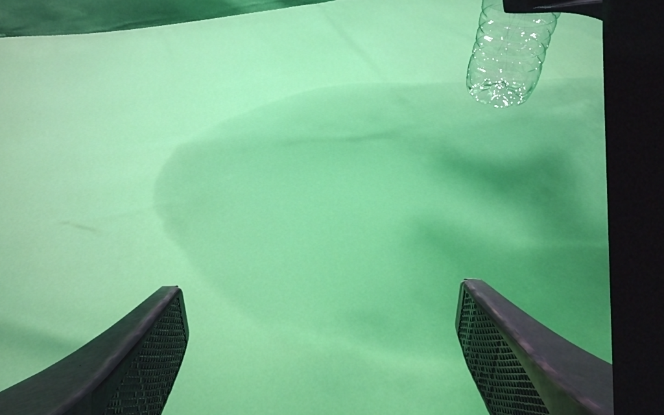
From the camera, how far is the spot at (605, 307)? Looks like 0.276 metres.
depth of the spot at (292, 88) It's roughly 0.469 metres from the lens.
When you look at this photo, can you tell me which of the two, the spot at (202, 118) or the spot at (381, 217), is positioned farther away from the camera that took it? The spot at (202, 118) is the farther one.
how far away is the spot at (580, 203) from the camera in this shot The camera is 0.342 metres from the spot at (580, 203).
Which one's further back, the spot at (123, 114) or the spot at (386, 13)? Looks like the spot at (386, 13).
